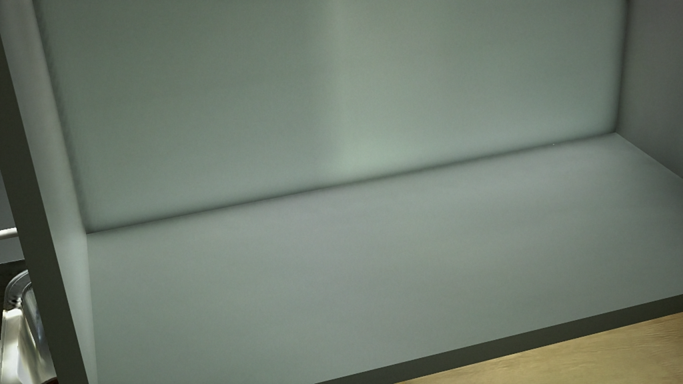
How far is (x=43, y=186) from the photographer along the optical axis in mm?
528

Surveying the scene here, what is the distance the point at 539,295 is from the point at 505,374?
670 millimetres

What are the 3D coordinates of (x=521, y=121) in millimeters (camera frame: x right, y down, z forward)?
(189, -74, 922)

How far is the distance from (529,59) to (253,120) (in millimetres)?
286

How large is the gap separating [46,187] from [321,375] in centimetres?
23.5

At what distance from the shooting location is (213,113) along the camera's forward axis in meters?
0.821

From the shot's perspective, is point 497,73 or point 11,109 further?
point 497,73

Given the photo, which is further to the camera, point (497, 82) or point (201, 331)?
point (497, 82)

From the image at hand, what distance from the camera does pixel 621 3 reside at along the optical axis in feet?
2.930

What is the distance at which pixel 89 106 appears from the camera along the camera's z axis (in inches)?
30.88

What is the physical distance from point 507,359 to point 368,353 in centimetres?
76.7

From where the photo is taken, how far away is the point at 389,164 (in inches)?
35.41

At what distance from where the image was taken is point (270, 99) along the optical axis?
2.724ft

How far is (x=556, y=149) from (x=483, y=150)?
0.079 m

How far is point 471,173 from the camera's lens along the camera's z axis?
35.42 inches

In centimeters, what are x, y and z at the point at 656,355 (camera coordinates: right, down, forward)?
(48.6, 25.2, 136.0)

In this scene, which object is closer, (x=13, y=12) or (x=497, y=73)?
(x=13, y=12)

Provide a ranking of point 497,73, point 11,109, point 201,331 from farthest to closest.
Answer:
point 497,73 → point 201,331 → point 11,109

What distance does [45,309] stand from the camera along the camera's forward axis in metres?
0.542

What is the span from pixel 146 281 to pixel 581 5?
50.1cm

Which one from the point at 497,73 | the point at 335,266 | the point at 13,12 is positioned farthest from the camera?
the point at 497,73

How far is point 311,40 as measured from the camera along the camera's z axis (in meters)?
0.816

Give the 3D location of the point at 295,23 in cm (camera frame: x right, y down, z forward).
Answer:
(-4.2, -15.4, 80.4)
